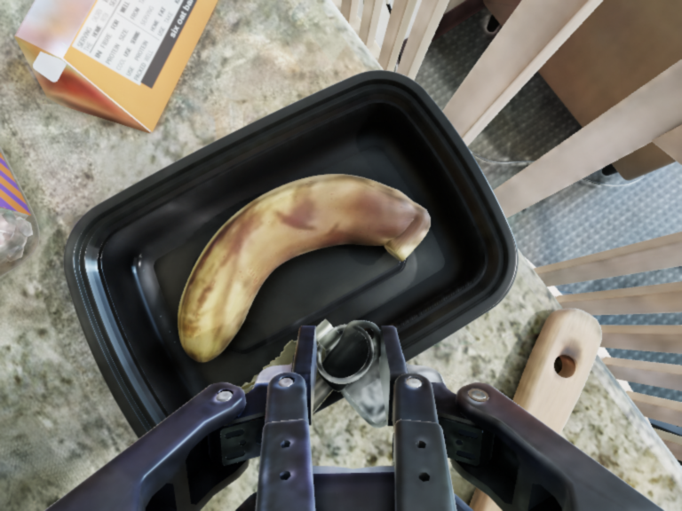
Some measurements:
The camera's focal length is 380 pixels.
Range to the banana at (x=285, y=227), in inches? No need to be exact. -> Roughly 8 in.
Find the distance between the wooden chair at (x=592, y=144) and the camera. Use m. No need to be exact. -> Roughly 0.27 m.
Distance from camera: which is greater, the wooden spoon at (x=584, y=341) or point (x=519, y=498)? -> The wooden spoon at (x=584, y=341).
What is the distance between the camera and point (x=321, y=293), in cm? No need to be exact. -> Roughly 24 cm.
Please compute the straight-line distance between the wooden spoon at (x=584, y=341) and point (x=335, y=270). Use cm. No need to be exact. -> Roughly 15 cm.
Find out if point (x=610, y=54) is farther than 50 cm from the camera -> Yes.
